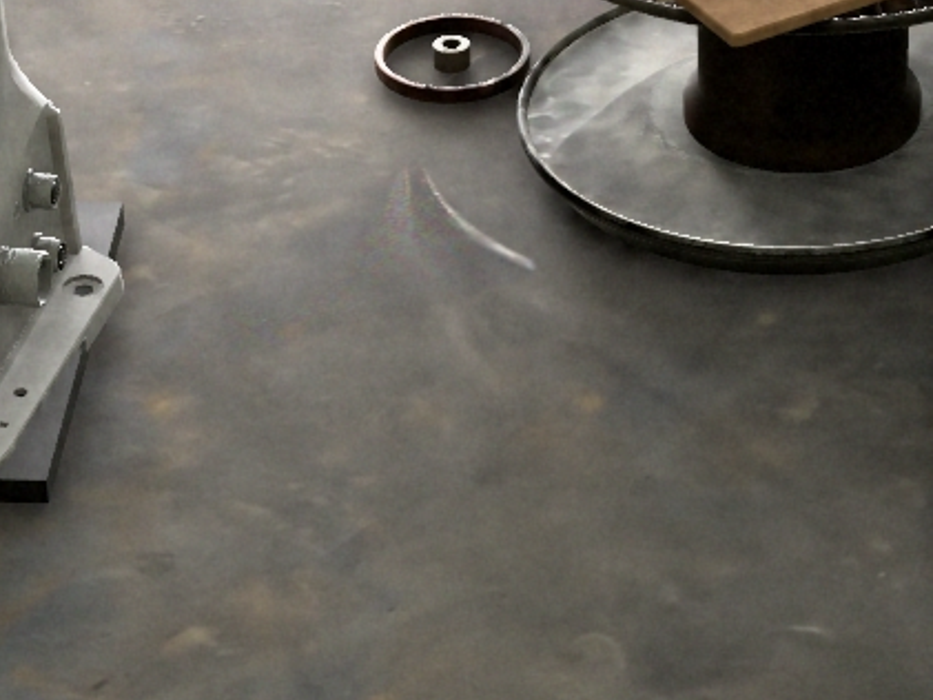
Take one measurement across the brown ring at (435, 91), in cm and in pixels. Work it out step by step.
Actual size ≈ 6.9 cm
Edge pixels: (374, 58), (529, 58)
Apparent size = 529 − 374 = 155 px
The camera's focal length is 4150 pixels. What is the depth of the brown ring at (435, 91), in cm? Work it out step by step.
Distance from the camera = focal length × actual size / apparent size = 4150 × 6.9 / 155 = 184.7 cm
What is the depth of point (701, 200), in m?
1.71
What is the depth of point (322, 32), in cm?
189.3
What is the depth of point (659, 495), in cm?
157.3
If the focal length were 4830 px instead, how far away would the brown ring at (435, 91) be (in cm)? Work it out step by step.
Distance from the camera = focal length × actual size / apparent size = 4830 × 6.9 / 155 = 215.0 cm
